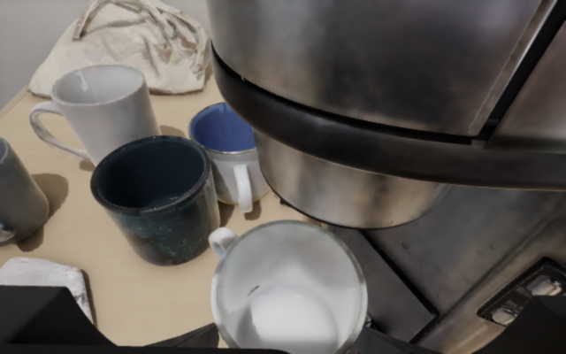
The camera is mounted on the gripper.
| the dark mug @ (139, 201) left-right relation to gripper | Left. |
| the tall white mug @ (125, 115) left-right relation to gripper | Left. |
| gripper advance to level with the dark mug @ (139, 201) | 188 mm. |
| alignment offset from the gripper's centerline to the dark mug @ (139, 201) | Left by 164 mm / down by 29 mm. |
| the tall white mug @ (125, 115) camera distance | 309 mm. |
